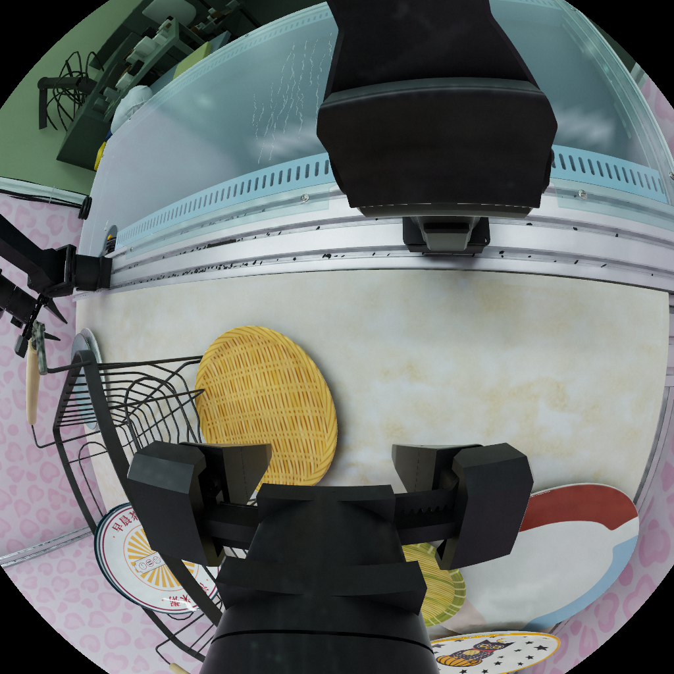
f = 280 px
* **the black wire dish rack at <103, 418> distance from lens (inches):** 6.0
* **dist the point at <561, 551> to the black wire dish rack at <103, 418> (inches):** 16.7
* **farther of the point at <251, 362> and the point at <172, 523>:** point at <251, 362>
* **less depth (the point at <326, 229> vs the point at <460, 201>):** point at <460, 201>
